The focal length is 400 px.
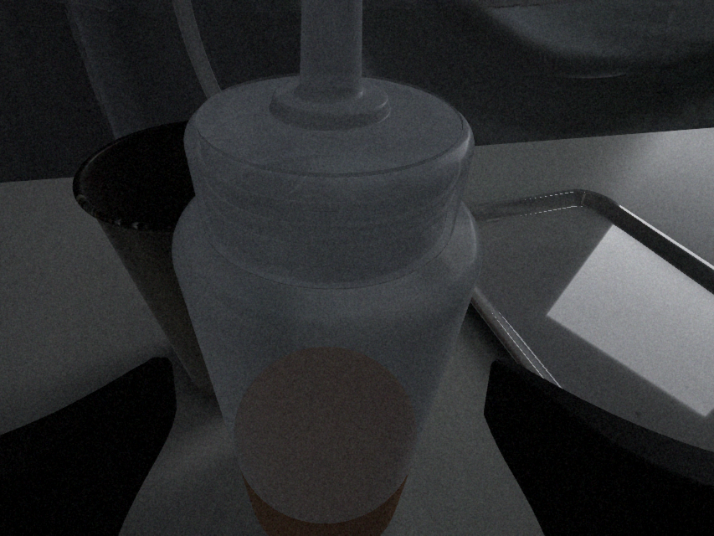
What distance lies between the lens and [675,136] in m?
0.519

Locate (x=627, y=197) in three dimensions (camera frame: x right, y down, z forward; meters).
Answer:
(0.259, -0.068, 0.399)

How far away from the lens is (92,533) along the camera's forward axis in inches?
3.19

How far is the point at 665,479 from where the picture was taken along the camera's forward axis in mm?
67

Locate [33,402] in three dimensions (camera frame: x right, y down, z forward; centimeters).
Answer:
(-17.2, 7.1, 20.1)

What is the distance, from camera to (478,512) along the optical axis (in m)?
0.180

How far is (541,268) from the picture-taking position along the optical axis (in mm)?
303

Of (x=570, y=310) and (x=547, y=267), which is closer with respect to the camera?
(x=570, y=310)

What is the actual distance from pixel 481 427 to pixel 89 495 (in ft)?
0.592

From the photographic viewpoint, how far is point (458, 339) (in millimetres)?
253

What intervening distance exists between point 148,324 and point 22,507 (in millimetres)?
200

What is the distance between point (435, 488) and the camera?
0.609 feet

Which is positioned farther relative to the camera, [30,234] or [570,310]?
[30,234]

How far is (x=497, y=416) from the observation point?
0.402 feet

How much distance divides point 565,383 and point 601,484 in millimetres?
164

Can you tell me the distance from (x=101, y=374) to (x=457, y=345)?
0.209m

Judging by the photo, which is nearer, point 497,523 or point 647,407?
point 497,523
